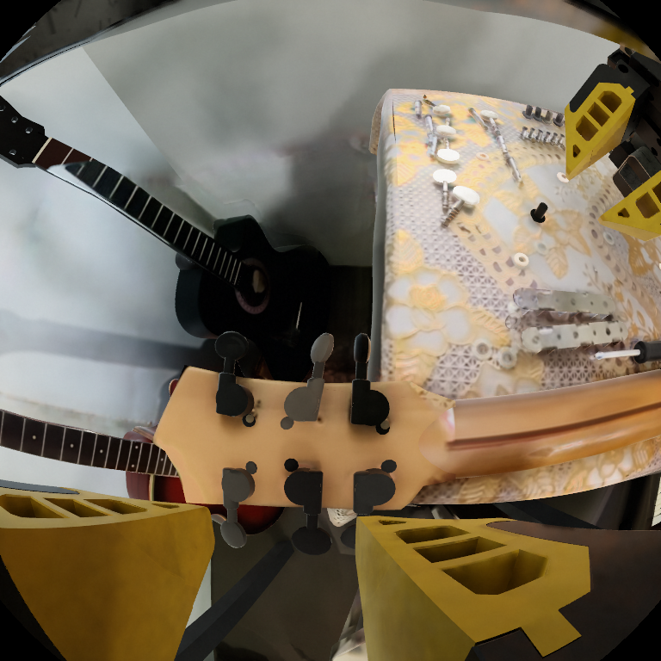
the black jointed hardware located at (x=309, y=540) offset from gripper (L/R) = Right by 0.003 metres
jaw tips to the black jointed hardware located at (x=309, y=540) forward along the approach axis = 0.056 metres
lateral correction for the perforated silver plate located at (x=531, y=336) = Right
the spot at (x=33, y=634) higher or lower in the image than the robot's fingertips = Lower
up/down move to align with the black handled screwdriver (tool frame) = Up by 0.043 metres
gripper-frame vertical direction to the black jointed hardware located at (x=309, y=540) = Down
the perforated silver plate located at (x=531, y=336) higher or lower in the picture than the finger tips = Higher
